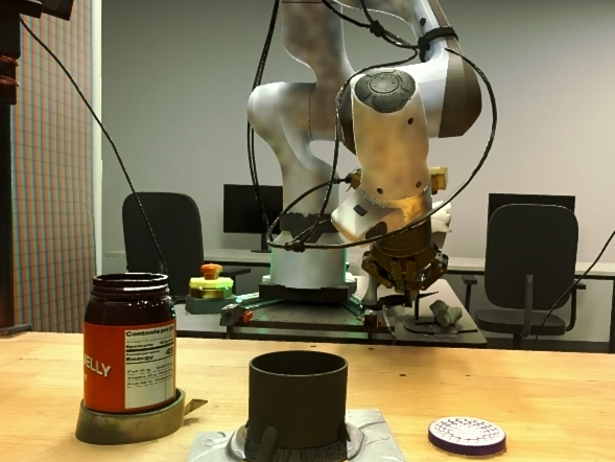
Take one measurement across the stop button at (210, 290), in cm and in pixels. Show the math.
True size ≈ 9.6 cm
Opposite edges: (210, 264), (210, 314)
Apparent size = 314 - 264 = 50 px
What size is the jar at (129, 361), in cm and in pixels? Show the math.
True size ≈ 12.4 cm
Opposite edges: (129, 273), (129, 414)
Apparent size = 414 - 273 = 141 px
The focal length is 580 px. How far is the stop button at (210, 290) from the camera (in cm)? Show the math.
Depth = focal length · true size / apparent size = 580 · 9.6 / 50 = 111.4 cm
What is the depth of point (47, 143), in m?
1.587
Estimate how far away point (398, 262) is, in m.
0.798
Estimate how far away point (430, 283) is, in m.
0.821
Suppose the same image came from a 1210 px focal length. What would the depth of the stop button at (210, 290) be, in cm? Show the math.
Depth = focal length · true size / apparent size = 1210 · 9.6 / 50 = 232.3 cm
